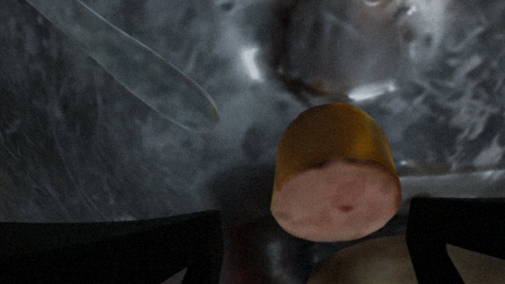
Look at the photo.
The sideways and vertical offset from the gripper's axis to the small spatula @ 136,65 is 6.0 cm left and 4.5 cm up.
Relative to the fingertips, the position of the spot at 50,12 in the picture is higher.
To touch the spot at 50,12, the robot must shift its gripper 9.6 cm left, 6.6 cm up and 1.6 cm forward.
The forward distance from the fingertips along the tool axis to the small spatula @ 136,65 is 2.3 cm.
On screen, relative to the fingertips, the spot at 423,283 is lower.
